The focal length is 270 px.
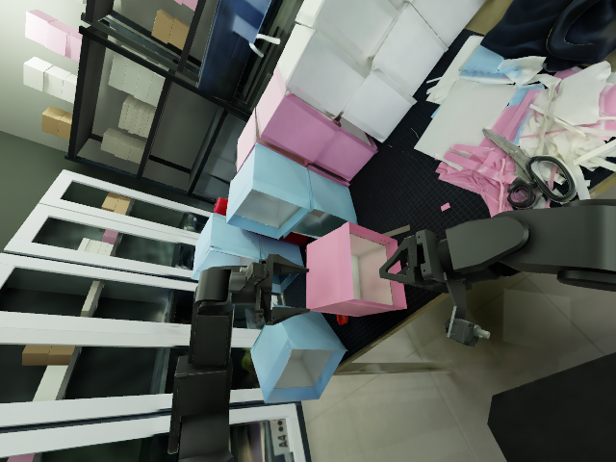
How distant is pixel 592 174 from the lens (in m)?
0.368

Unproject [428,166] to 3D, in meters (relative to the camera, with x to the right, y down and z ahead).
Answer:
(0.274, -0.145, 0.602)

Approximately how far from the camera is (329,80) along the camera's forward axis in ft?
1.992

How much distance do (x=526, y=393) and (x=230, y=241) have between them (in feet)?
3.203

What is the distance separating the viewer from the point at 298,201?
2.142 ft

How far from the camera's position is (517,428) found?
2.507 ft

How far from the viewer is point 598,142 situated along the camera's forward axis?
1.210 feet

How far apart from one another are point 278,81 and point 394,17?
28.7 cm

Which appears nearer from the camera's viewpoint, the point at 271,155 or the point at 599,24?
the point at 599,24

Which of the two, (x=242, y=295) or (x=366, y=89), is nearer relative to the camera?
(x=242, y=295)

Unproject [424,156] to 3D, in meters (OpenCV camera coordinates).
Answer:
(0.273, -0.174, 0.618)

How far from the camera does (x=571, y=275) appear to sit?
238 mm

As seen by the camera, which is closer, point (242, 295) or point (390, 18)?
point (242, 295)

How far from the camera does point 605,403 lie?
64.2 cm

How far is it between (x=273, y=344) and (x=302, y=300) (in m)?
0.237

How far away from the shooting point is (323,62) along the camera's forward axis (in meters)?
0.581

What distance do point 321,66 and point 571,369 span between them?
3.303 feet
